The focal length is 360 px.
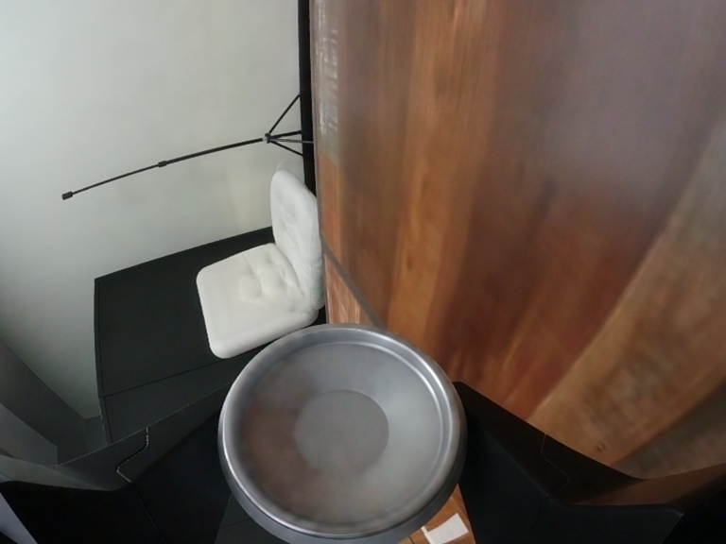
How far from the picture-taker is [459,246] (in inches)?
7.71

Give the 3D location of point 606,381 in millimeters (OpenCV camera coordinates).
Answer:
(102, 46, 123)

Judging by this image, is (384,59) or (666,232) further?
(384,59)

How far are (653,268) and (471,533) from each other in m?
0.331

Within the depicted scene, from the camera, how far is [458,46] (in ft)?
0.465

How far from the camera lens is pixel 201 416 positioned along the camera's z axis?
0.218ft

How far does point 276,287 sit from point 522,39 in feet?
6.140

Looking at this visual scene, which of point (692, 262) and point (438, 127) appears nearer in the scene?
point (692, 262)

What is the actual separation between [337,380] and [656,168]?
0.113 meters

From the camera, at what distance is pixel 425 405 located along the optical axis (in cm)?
7.2

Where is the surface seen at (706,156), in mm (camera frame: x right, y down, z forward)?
(98, -33, 66)

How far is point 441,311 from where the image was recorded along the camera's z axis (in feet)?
0.767

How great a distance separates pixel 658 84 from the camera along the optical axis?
0.072 meters

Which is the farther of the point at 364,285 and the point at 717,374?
the point at 364,285

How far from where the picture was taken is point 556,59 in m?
0.102

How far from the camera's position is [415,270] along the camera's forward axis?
25.1 cm
